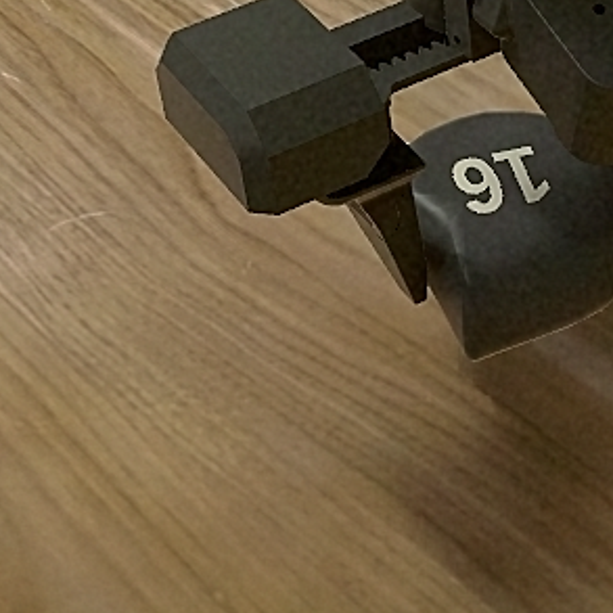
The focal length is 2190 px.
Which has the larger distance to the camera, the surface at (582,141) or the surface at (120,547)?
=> the surface at (120,547)
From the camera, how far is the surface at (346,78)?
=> 0.546 m
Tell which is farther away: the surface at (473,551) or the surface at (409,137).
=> the surface at (409,137)
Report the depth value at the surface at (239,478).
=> 0.645 m
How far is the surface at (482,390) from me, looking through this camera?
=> 0.660 m
